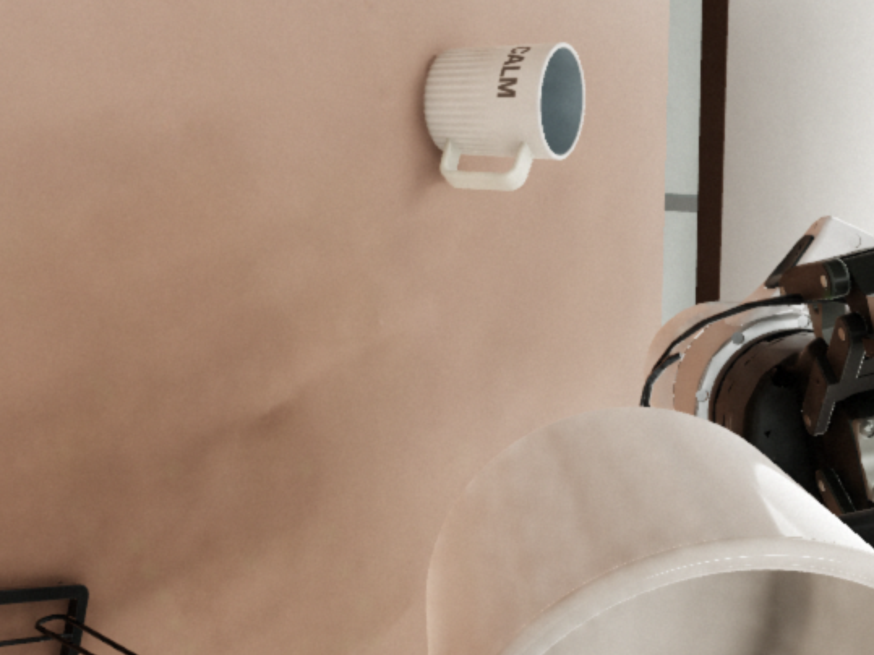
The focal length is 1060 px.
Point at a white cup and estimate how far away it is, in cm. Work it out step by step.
Position in the image: (462, 99)
Edges: (426, 122), (583, 113)
Size in pixels = √((583 - 426)² + (122 - 113)²) = 157 px
Real size ≈ 11.7 cm
Depth = focal length × real size / size in pixels = 1060 × 11.7 / 157 = 79.0 cm
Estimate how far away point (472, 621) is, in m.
0.175
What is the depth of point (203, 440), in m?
0.616
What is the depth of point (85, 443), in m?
0.540
